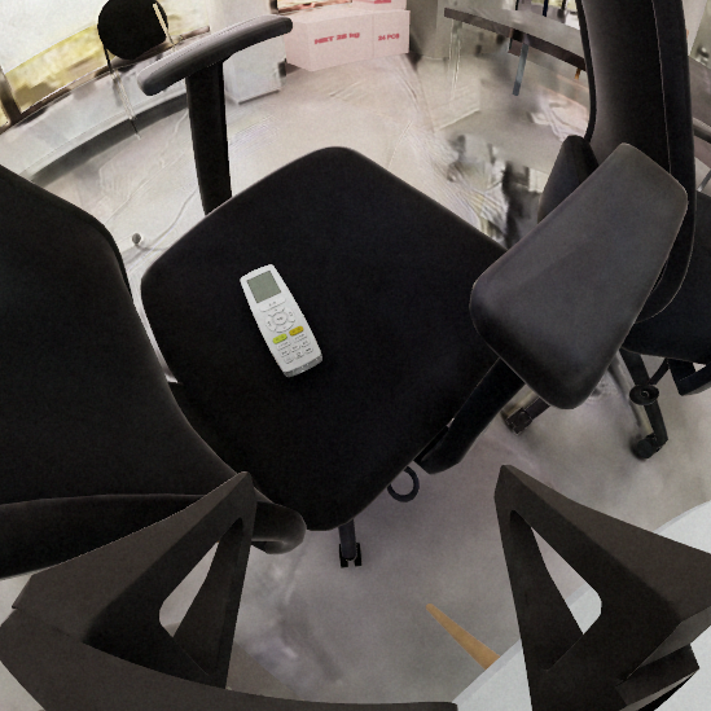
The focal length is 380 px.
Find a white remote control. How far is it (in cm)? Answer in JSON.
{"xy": [290, 339], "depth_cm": 40.4}
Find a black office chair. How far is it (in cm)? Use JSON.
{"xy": [646, 27], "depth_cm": 20.1}
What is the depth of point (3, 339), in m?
0.191
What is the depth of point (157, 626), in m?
0.049
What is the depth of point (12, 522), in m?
0.088
